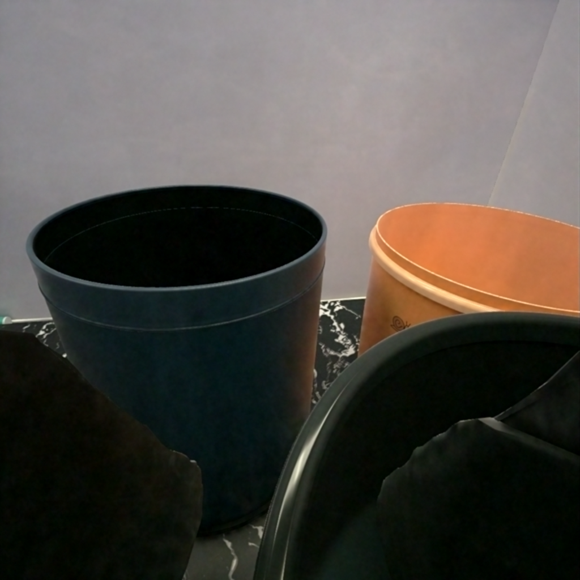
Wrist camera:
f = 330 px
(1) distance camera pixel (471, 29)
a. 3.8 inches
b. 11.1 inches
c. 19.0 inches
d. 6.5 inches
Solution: c
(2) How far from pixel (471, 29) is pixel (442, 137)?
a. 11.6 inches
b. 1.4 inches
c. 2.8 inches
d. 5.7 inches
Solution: d
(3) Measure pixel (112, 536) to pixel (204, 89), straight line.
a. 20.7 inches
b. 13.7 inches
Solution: a
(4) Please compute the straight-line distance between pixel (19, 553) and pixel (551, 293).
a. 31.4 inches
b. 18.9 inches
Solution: b
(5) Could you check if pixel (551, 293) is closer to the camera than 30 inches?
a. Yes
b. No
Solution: a
